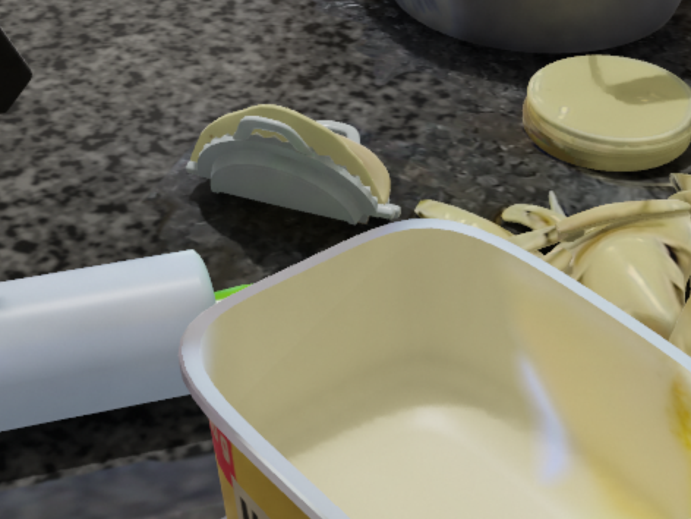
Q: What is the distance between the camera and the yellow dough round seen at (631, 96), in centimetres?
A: 63.7
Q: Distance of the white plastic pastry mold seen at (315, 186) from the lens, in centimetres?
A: 55.3
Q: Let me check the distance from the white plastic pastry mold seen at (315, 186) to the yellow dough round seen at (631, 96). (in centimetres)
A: 16.6
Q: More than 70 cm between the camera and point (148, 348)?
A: No
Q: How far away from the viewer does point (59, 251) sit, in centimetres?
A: 56.4
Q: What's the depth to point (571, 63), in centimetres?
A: 65.9
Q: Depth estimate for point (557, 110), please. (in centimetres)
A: 62.5
